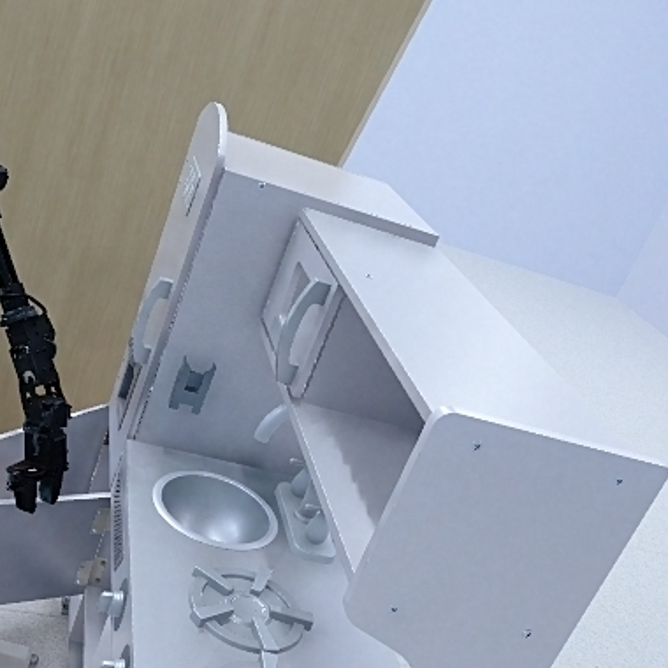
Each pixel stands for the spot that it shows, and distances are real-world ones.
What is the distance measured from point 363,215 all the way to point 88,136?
0.753 metres

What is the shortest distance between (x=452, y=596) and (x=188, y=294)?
1.878 feet

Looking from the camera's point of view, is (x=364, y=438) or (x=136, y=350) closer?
(x=364, y=438)

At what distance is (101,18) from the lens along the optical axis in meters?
1.617

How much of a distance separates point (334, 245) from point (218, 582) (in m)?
0.391

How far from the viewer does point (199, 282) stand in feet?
3.781

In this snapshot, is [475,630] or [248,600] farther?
[248,600]

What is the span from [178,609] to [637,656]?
61.46 inches

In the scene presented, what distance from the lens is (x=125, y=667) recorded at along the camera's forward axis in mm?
885

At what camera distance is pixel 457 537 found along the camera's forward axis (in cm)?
70.0

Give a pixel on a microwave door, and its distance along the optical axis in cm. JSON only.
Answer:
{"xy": [303, 310], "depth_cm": 96.7}

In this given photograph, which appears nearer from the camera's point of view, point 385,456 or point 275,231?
point 385,456

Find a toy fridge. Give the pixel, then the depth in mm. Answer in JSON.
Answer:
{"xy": [150, 320], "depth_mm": 1279}

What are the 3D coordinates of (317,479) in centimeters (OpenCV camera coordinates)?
(-1.6, 13.5, 85.7)

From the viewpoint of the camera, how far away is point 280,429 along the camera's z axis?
1264 millimetres

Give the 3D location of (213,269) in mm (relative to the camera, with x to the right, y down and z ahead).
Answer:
(-150, -80, 1150)

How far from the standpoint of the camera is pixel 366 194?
1.281 m

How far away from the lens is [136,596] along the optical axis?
3.070 feet

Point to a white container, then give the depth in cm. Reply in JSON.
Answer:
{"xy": [7, 661], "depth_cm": 136.4}

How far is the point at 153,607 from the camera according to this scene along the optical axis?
0.931m
